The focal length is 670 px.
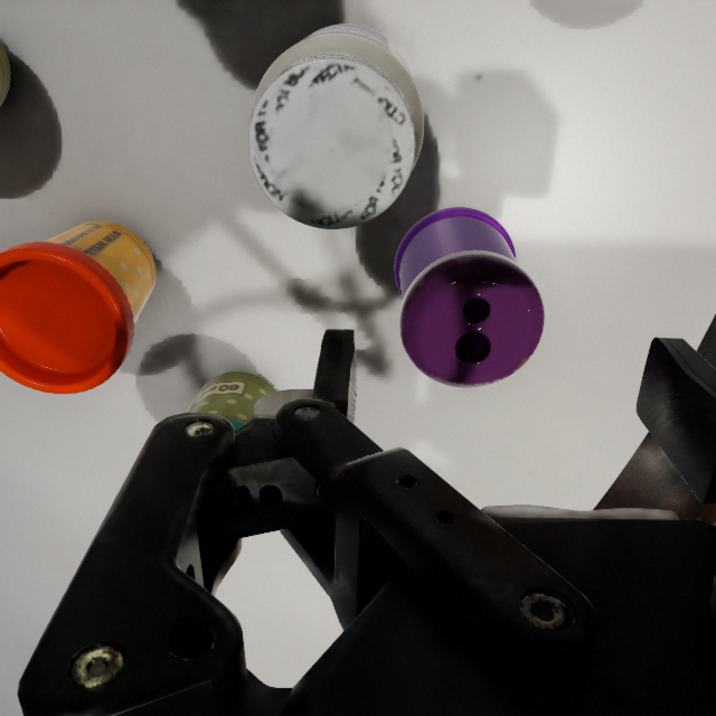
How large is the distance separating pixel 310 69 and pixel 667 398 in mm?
109

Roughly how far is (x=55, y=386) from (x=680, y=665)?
0.664 feet

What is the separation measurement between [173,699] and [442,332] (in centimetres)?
15.1

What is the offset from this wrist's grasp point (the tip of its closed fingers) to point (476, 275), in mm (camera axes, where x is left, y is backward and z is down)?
(0, -26, -23)

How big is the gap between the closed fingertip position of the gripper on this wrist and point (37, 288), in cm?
14.5

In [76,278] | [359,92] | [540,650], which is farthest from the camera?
[76,278]

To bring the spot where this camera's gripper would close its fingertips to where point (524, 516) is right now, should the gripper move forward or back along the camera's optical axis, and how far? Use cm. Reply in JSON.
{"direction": "back", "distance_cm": 7.2}

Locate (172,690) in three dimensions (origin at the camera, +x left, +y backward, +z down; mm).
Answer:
(20, -71, 35)

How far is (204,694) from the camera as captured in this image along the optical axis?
2.88 inches

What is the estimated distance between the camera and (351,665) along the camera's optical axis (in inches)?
3.03

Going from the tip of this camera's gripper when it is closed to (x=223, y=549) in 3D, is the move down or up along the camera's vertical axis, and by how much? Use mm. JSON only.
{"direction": "down", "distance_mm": 36}

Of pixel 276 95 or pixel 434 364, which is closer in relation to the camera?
pixel 276 95

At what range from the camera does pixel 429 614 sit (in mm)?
84

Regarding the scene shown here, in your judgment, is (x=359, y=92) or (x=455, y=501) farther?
(x=359, y=92)

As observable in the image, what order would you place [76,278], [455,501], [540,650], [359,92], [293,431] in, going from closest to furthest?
[540,650] < [455,501] < [293,431] < [359,92] < [76,278]

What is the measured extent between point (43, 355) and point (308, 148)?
125 millimetres

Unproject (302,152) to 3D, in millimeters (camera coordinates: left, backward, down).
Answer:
(13, -159, -49)

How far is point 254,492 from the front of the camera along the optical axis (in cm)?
11.8

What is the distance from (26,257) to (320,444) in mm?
138

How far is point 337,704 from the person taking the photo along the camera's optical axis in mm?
72

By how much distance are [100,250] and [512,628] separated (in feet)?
0.64

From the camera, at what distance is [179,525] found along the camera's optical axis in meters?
0.09

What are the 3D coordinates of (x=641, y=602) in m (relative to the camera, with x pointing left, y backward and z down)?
(-0.036, -0.086, 0.031)

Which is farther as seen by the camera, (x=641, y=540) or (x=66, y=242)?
(x=66, y=242)

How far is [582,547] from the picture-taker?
0.09 m

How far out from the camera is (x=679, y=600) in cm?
8.6

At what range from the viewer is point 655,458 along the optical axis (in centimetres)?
119.0
